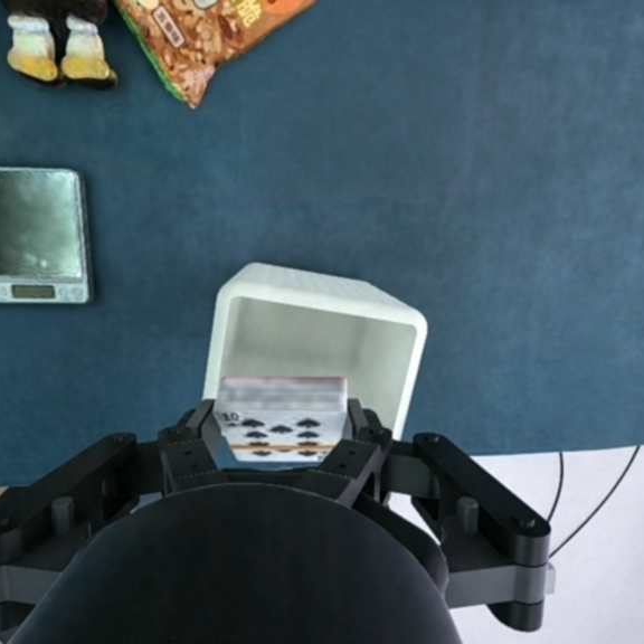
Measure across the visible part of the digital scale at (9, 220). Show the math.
Actual span ≈ 12.6 cm
Edge pixels: (21, 167), (32, 302)
Span in the image = √((32 - 21)² + (302 - 167)²) = 135 px
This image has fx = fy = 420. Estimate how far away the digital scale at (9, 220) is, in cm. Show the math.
Depth = focal length × actual span / span in the image = 420 × 12.6 / 135 = 39.2 cm
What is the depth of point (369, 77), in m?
0.406
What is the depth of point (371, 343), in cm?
41.5
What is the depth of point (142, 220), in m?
0.420
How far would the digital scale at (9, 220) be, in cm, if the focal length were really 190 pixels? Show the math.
Depth = focal length × actual span / span in the image = 190 × 12.6 / 135 = 17.7 cm
